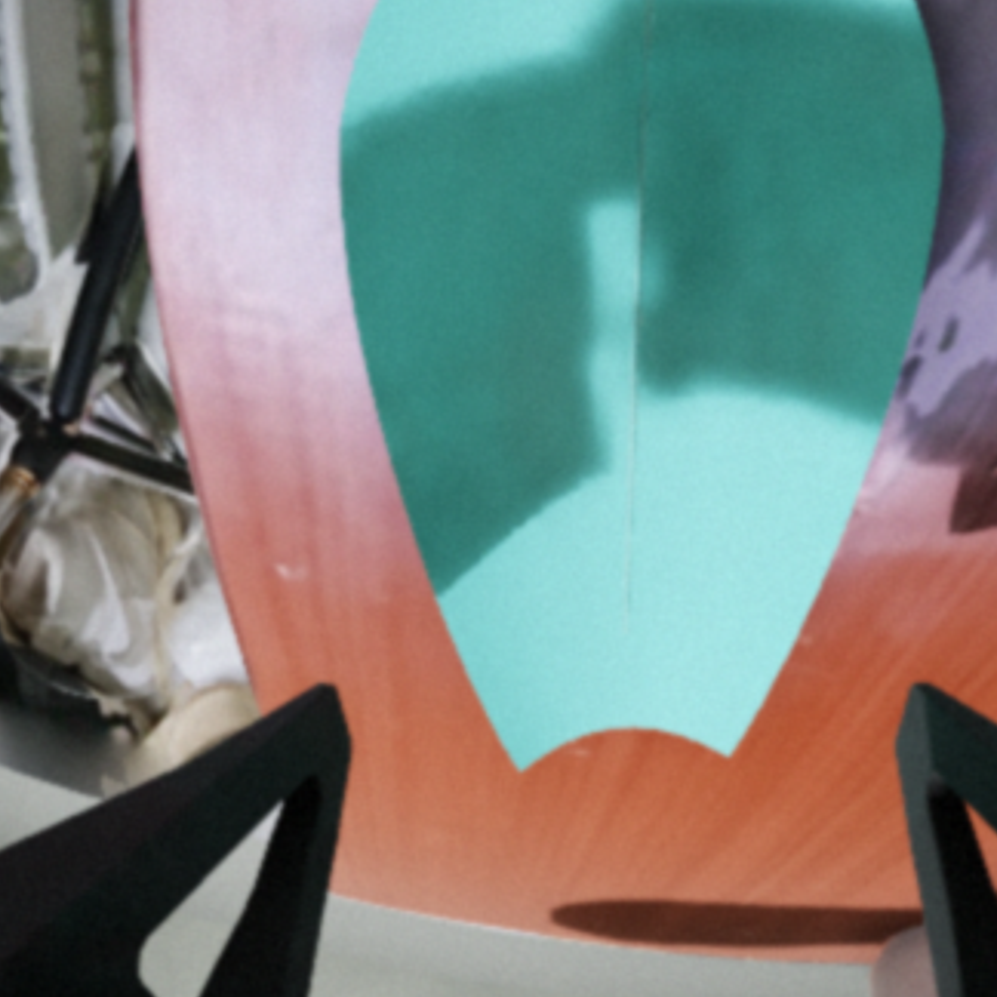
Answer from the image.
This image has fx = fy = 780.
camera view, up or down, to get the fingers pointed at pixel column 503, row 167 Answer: up
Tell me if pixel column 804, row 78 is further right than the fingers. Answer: yes
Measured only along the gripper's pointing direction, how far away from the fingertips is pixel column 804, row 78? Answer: ~0.010 meters
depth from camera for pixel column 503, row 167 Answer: ~0.088 meters
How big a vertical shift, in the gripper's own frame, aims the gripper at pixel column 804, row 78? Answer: 0.091 meters up
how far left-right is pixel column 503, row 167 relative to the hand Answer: 0.016 meters to the left
